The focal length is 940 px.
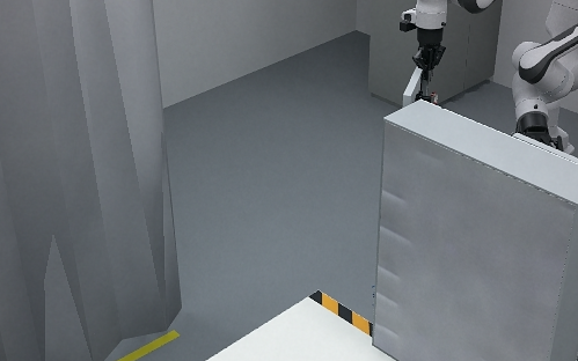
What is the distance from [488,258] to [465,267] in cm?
9.4

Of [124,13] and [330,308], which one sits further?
[124,13]

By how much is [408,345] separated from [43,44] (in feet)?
5.269

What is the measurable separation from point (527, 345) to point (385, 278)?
1.623ft

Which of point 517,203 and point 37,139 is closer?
point 517,203

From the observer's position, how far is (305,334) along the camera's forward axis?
2.993 metres

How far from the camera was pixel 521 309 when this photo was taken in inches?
94.82

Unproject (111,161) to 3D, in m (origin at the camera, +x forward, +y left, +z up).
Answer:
(3.723, 0.702, 0.076)

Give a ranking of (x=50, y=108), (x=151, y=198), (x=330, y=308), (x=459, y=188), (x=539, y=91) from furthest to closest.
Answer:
1. (x=151, y=198)
2. (x=50, y=108)
3. (x=330, y=308)
4. (x=539, y=91)
5. (x=459, y=188)

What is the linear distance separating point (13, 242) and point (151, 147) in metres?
0.645

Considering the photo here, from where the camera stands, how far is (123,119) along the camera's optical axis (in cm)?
364.6

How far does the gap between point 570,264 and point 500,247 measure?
193 millimetres

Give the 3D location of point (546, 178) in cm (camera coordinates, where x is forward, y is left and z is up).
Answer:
(224.6, -62.0, 0.4)

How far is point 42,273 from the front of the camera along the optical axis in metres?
3.693

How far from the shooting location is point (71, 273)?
3.734m

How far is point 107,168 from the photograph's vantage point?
3.732 meters

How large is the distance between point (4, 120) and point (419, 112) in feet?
5.139

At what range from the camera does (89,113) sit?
359.1 cm

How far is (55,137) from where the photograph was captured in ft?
11.233

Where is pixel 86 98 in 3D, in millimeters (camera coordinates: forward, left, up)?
(3554, 766, 308)

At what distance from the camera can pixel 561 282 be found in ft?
7.473

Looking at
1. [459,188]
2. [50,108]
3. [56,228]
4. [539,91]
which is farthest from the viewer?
[56,228]

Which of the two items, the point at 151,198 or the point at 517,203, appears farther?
the point at 151,198
